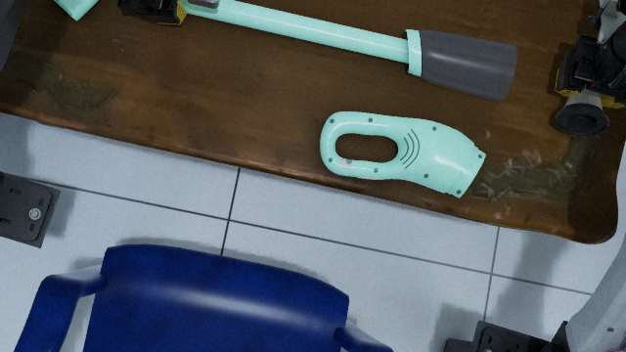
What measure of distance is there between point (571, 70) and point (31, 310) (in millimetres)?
740

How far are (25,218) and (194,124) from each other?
0.828 ft

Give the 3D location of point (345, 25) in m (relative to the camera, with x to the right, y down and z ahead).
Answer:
(0.047, -0.214, 1.251)

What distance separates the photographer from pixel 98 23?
1208 mm

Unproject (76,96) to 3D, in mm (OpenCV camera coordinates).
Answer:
(-320, -108, 1190)

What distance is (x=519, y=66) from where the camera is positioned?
50.16 inches

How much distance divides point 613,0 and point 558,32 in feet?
0.442

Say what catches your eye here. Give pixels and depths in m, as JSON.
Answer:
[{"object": "smoky clear dust cup", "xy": [464, 57], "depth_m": 1.185}, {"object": "mint green vacuum tube", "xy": [320, 34], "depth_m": 1.200}]

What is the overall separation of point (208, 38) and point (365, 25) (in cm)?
22.3

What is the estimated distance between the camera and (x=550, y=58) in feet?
4.204

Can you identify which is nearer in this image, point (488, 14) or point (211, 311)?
point (211, 311)

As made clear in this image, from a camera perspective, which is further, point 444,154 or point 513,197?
point 513,197

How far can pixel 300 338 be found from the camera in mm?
1184

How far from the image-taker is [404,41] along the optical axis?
120.8 cm

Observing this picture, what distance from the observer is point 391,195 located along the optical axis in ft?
4.018

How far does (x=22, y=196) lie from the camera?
113.5 centimetres

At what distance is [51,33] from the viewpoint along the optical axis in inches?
47.16
